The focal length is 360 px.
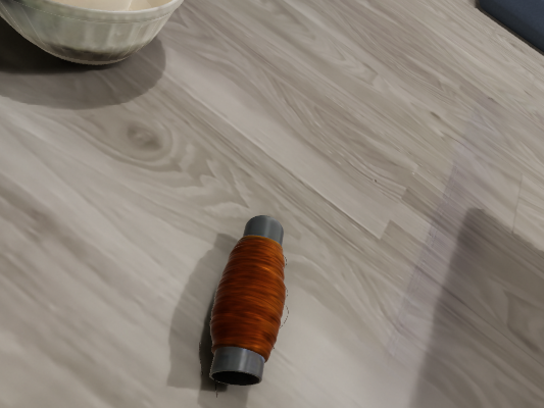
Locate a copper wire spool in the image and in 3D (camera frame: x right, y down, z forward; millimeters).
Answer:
(259, 253), at (-8, 35, 258)

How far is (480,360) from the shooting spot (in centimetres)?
32.3

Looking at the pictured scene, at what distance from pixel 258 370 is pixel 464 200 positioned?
0.36 m

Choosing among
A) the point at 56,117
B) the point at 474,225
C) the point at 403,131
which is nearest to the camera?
the point at 56,117

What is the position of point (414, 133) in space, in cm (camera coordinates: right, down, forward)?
(20.1, -9.9, 50.2)

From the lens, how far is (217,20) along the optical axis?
1.608 ft

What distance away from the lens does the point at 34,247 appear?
0.839 feet

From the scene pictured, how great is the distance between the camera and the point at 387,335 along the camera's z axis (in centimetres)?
30.7

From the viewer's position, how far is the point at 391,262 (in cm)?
35.4

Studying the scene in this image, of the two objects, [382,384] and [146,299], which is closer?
[146,299]

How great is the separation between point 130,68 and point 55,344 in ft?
0.90

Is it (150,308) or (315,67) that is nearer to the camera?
(150,308)

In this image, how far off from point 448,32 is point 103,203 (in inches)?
31.68

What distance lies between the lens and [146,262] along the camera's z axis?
10.82 inches

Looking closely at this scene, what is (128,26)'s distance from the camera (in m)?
0.31

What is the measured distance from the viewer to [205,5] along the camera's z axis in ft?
1.64

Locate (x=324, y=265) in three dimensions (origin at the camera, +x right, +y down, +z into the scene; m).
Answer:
(0.047, 0.056, 0.325)

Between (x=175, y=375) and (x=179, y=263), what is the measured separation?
0.260ft
